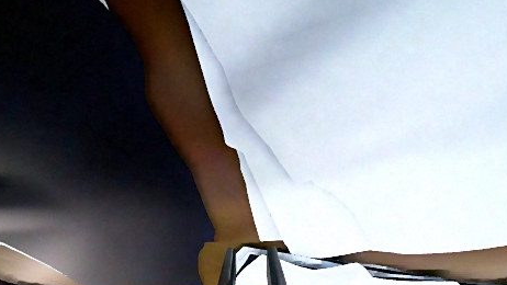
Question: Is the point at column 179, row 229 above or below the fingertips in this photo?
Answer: In the photo, the point at column 179, row 229 is above the fingertips.

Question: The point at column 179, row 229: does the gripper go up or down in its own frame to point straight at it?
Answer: To aim directly at the point at column 179, row 229, the end effector must shift, in its own frame, down.

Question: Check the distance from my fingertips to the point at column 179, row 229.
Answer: Measured at the fingertips, my distance to the point at column 179, row 229 is 152 mm.

